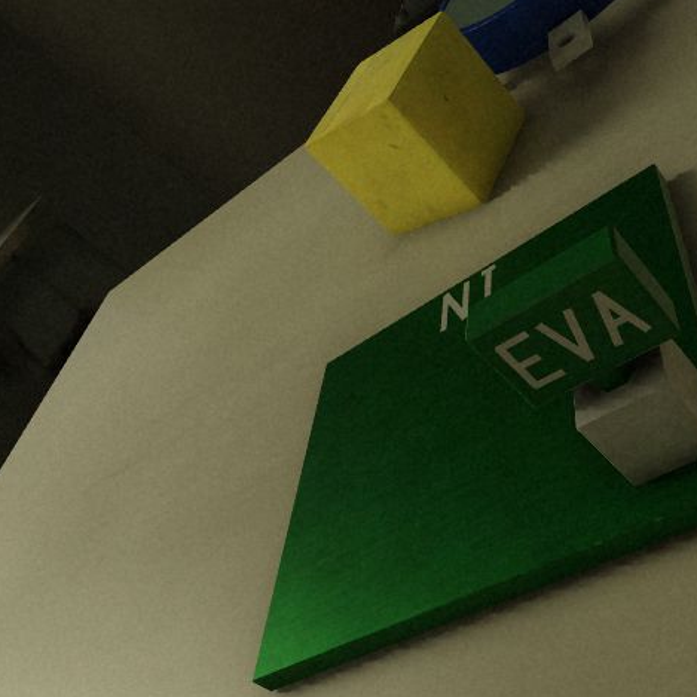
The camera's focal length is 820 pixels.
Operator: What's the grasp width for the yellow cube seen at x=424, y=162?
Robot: I'd say 83 mm.
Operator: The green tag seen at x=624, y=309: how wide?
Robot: About 37 mm.
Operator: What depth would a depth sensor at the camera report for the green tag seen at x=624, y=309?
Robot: About 158 mm from the camera.
